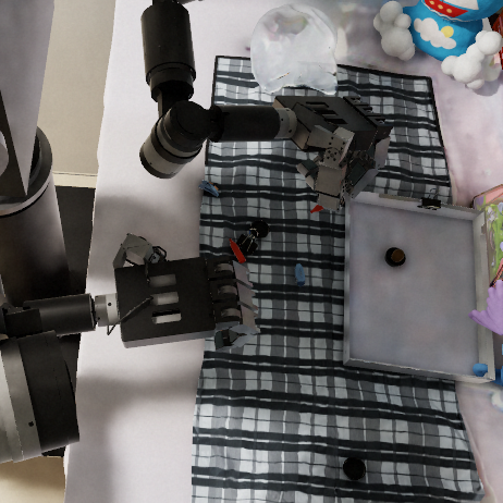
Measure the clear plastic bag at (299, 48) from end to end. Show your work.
Physical size ≈ 15.7 cm
Endpoints: (250, 48), (335, 48)
Apparent size = 335 - 250 = 85 px
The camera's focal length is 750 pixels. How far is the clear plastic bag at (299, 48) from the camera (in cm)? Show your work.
Depth = focal length × physical size / apparent size = 750 × 15.7 / 85 = 138.5 cm
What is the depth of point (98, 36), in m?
1.64
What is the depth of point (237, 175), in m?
1.30
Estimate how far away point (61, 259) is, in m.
1.32
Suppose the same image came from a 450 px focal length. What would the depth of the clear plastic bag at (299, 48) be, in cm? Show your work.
Depth = focal length × physical size / apparent size = 450 × 15.7 / 85 = 83.1 cm
